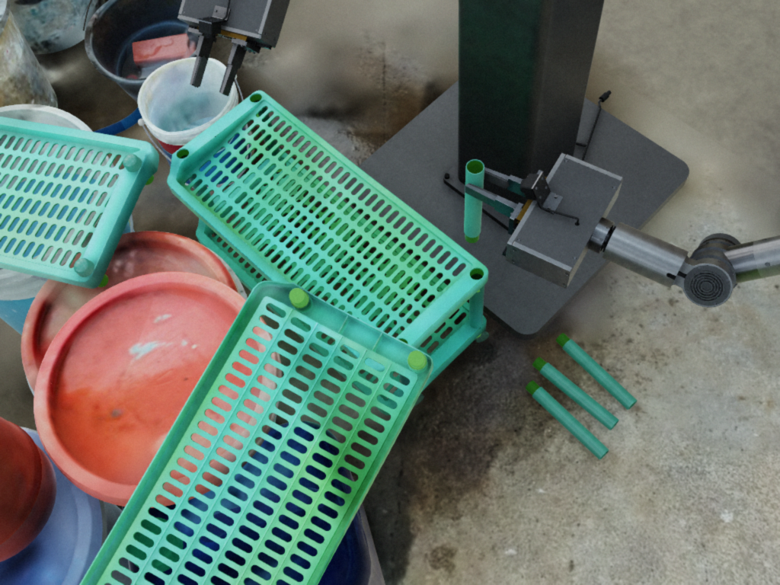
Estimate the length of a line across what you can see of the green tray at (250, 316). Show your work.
True size: about 24.5 cm
Edge pixels: (173, 423), (349, 525)
Apparent size = sqrt((349 - 173)^2 + (525 - 423)^2) = 203 px
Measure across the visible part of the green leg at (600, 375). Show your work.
True size: about 17.3 cm
Edge pixels: (558, 336), (633, 405)
Apparent size = sqrt((633 - 558)^2 + (405 - 336)^2) = 102 px
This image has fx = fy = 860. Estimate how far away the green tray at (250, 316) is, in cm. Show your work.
Depth = focal length * true size / apparent size = 860 * 24.5 / 203 = 103.8 cm
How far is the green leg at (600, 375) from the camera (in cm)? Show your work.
Depth = focal length * true size / apparent size = 860 * 17.3 / 102 = 145.9 cm
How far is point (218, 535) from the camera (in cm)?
102.3
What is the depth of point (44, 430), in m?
1.071
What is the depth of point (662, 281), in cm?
101.0
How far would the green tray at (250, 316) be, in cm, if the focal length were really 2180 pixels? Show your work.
Depth = focal length * true size / apparent size = 2180 * 24.5 / 203 = 263.1 cm
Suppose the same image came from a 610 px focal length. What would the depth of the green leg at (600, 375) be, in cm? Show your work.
Depth = focal length * true size / apparent size = 610 * 17.3 / 102 = 103.5 cm
